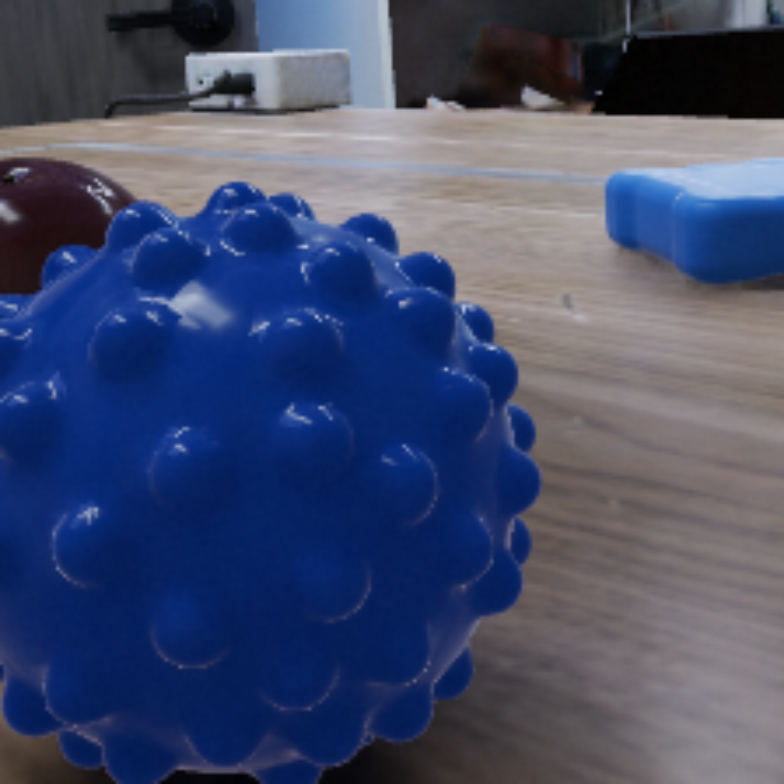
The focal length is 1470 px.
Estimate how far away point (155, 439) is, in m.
0.127
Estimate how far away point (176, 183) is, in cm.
71.0
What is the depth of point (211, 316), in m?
0.133
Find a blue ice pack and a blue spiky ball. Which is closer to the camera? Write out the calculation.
Blue ice pack: at (719, 246), depth ≈ 39.0 cm
Blue spiky ball: at (215, 561), depth ≈ 12.6 cm
Compare the depths: 12.6 < 39.0
Closer: blue spiky ball
